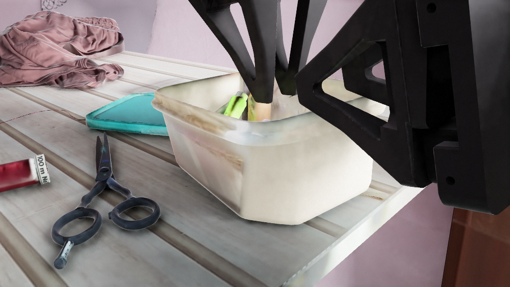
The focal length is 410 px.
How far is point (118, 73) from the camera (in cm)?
57.5
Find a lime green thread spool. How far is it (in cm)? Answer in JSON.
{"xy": [232, 110], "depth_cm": 27.7}
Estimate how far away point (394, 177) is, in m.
0.143
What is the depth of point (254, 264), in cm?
18.6
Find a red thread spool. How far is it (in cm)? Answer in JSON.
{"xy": [31, 176], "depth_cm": 25.8}
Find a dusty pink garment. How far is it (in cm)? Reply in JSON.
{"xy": [69, 55], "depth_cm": 60.1}
